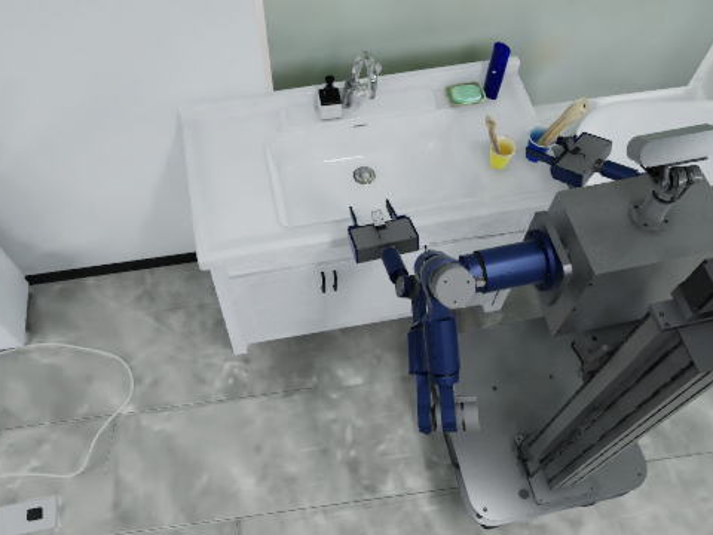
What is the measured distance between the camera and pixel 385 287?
2.162 meters

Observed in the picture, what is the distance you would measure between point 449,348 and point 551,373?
2.795 ft

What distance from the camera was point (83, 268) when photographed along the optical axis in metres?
2.582

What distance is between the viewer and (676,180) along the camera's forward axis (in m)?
1.131

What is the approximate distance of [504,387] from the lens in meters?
2.060

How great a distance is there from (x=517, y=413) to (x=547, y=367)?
0.585 feet

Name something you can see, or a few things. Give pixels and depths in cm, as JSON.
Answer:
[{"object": "yellow cup", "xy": [498, 159], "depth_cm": 188.5}, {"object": "chrome tap", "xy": [348, 91], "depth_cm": 193.6}, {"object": "dark blue container", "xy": [495, 64], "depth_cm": 195.0}, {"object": "toothbrush sachet", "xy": [565, 122], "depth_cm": 181.1}]

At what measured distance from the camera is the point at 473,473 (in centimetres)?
193.3

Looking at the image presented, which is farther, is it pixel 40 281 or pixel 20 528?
pixel 40 281

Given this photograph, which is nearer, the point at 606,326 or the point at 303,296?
the point at 606,326

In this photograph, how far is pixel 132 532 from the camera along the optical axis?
217.9 centimetres

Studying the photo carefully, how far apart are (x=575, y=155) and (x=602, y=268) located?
27.17 inches

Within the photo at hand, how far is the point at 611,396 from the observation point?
143.4cm

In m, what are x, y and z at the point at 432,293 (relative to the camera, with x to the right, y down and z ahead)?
(0.137, 0.046, 1.236)

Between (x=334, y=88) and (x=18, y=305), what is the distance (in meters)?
1.439

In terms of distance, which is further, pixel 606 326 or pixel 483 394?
pixel 483 394

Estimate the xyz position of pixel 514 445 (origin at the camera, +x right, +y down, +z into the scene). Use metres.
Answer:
(0.450, 0.505, 1.975)

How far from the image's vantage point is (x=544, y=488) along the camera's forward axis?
190.4 centimetres
